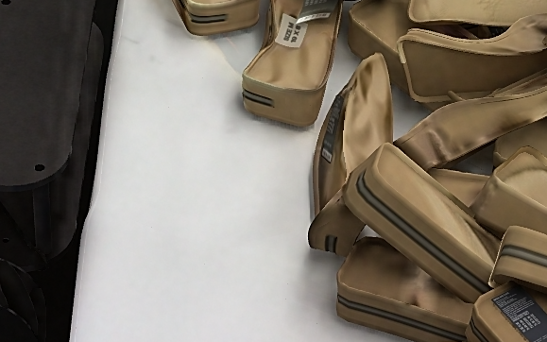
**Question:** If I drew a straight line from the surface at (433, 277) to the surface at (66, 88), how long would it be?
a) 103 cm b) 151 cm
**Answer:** a

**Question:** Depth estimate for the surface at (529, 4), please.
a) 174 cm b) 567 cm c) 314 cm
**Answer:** c

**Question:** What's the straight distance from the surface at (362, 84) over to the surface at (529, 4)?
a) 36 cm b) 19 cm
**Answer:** b

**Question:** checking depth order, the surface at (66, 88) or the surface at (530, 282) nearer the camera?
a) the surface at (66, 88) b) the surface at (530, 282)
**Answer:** b

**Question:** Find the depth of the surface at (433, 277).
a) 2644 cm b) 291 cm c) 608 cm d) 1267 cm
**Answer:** b

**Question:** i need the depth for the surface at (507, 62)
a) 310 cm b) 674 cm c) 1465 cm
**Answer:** a

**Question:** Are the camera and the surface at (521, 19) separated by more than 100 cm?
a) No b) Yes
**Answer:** b

